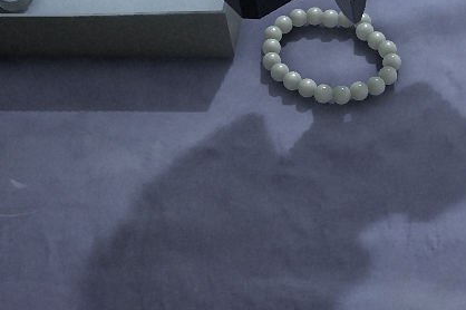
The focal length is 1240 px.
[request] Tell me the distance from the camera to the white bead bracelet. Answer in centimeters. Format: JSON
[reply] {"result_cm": 67.8}
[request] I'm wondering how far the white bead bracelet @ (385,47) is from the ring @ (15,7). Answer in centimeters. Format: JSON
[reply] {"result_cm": 21.8}
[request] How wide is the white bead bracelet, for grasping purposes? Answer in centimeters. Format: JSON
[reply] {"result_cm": 7.7}
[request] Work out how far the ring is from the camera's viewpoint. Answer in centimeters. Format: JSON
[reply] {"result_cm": 71.6}
